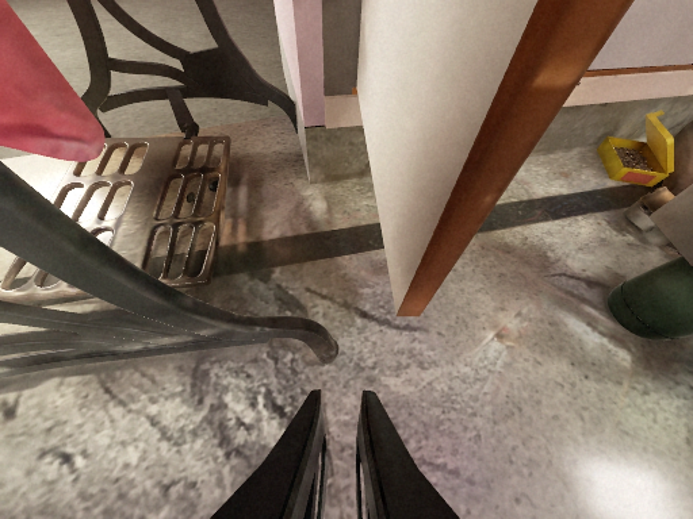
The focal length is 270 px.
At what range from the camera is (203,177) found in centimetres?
42.3

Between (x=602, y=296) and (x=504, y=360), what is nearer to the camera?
(x=504, y=360)

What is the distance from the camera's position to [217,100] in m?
0.66

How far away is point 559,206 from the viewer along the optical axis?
1.639ft

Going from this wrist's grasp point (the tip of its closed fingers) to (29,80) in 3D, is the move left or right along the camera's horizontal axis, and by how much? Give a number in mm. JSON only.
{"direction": "left", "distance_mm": 247}

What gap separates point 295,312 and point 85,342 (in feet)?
0.67

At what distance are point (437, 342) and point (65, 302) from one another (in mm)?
496

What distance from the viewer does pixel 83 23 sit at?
392 mm

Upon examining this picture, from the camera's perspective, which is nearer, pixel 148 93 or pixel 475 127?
pixel 475 127

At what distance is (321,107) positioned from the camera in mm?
398

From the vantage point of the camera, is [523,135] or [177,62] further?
[177,62]

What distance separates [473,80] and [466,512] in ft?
1.17

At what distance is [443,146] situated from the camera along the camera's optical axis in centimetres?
9.8

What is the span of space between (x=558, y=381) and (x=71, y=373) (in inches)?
22.74

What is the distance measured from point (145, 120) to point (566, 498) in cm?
92.3

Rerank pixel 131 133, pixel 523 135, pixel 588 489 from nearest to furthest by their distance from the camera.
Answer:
pixel 523 135 → pixel 588 489 → pixel 131 133

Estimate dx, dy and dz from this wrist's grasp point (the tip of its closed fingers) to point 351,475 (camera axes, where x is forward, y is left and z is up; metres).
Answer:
(0.184, -0.007, -0.169)

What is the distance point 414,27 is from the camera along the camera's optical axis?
0.13 m

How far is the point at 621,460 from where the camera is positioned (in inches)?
11.28

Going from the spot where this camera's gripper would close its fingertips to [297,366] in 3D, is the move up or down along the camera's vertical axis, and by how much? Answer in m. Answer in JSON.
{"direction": "down", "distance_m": 0.082}

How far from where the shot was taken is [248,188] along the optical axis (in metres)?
0.49

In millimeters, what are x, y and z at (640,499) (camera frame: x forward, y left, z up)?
(269, -294, -240)

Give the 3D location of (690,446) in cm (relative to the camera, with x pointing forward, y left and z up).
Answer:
(29.6, -37.9, -20.6)

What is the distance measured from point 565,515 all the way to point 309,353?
0.30 metres

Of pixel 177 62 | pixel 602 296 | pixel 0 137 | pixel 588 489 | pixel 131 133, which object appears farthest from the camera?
pixel 177 62

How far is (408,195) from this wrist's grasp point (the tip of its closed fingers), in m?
0.11

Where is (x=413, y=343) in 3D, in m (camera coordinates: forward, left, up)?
(0.347, -0.086, -0.109)
